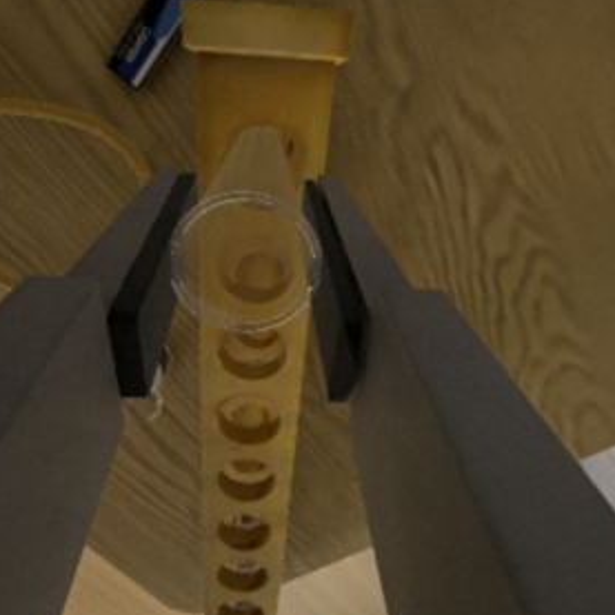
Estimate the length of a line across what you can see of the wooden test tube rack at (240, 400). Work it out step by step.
Physical size ~ 4.2 cm
Opposite edges: (202, 492), (290, 492)
Size in pixels = 290 - 202 = 88 px
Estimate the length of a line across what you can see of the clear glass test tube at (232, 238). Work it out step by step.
Physical size ~ 1.9 cm
Opposite edges: (171, 261), (301, 213)
Size in pixels = sqrt((301 - 171)**2 + (261 - 213)**2) = 139 px
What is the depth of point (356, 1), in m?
0.230
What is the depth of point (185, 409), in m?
0.341
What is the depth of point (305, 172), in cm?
13.3
